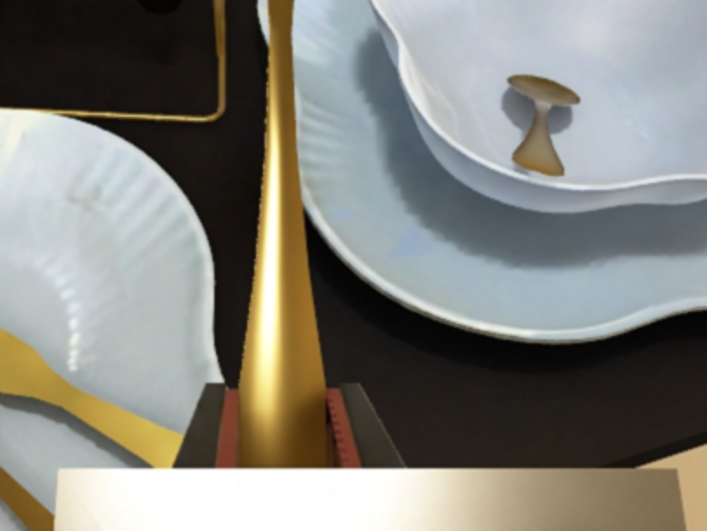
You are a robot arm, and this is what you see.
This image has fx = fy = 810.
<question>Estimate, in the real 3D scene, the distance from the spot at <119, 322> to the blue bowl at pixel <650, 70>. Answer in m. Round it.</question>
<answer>It comes to 0.27 m.</answer>
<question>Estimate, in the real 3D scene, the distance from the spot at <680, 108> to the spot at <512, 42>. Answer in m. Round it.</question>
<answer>It comes to 0.08 m.</answer>
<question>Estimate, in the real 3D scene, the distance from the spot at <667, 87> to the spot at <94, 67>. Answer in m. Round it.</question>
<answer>It comes to 0.26 m.</answer>
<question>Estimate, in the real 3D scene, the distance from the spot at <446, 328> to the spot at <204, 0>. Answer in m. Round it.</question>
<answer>It comes to 0.21 m.</answer>
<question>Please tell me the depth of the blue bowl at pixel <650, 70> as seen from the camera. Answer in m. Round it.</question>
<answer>Roughly 0.39 m.</answer>
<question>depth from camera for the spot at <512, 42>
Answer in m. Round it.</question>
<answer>It's about 0.40 m away.</answer>
